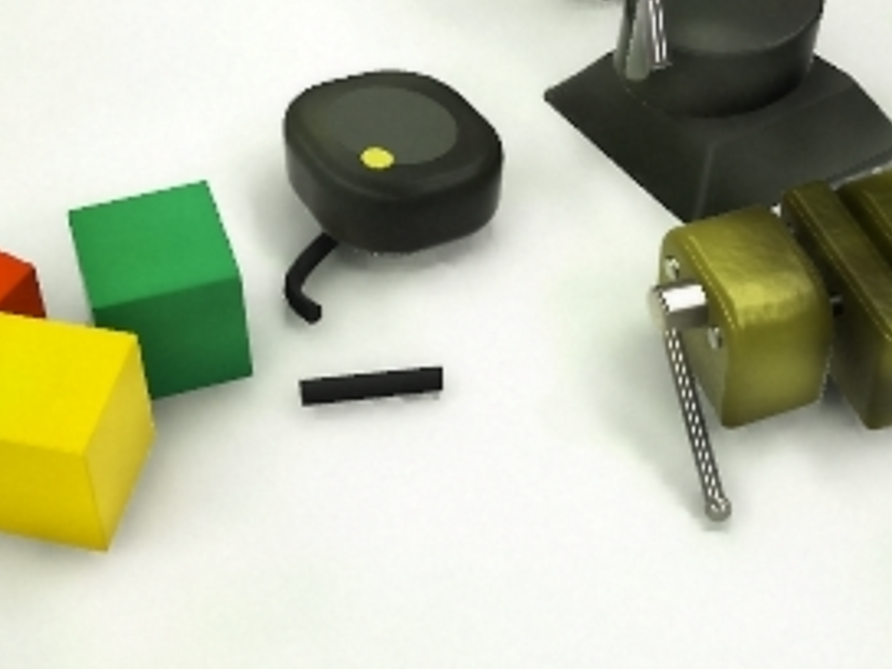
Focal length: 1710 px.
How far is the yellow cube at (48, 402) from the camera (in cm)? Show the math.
True size ≈ 6.9 cm
Opposite edges: (24, 537), (64, 322)
Size in the image = sqrt((64 - 24)^2 + (537 - 322)^2) = 219 px
Depth = focal length * true size / size in the image = 1710 * 6.9 / 219 = 53.9 cm
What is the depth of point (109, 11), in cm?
75.4
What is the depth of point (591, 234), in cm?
62.1
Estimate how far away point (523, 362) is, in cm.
57.8
